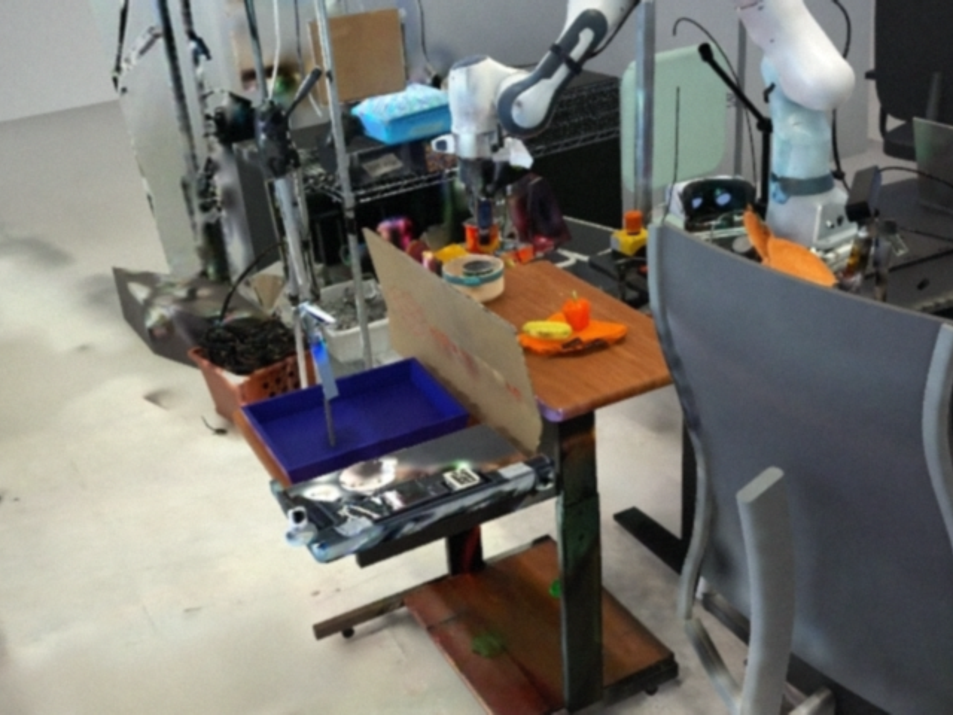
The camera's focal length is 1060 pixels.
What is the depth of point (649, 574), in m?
2.519
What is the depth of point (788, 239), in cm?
215.6
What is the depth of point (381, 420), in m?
1.983
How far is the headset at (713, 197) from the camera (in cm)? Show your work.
Physical size ≈ 18.3 cm
Opposite edges: (670, 206), (754, 189)
Apparent size = √((754 - 670)² + (206 - 189)²) = 86 px
Distance = focal length · physical size / apparent size = 1060 · 18.3 / 86 = 225.6 cm
